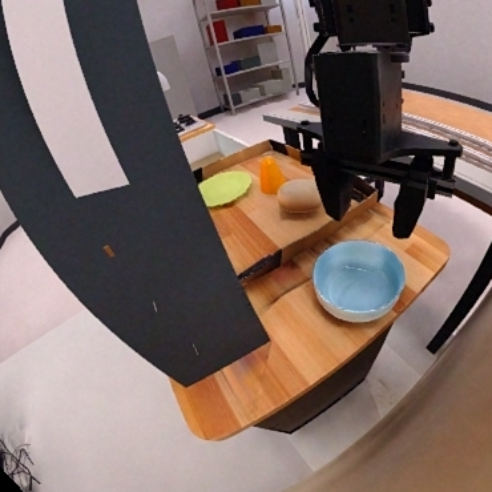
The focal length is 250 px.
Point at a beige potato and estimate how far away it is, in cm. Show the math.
Position in the image: (299, 192)
Endpoints: (294, 179), (302, 212)
Size in the image = sqrt((302 - 294)^2 + (212 - 179)^2) = 34 px
Real size: about 3.9 cm
Distance = focal length * real size / size in the image = 250 * 3.9 / 34 = 28.7 cm
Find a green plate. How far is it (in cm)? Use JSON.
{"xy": [228, 181], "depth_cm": 39.3}
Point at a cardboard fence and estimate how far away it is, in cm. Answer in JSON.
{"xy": [294, 247], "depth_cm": 24.0}
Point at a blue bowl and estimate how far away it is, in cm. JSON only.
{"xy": [365, 297], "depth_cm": 19.7}
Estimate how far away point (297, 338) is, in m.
0.185
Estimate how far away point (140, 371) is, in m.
0.681
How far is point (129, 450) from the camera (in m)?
0.463
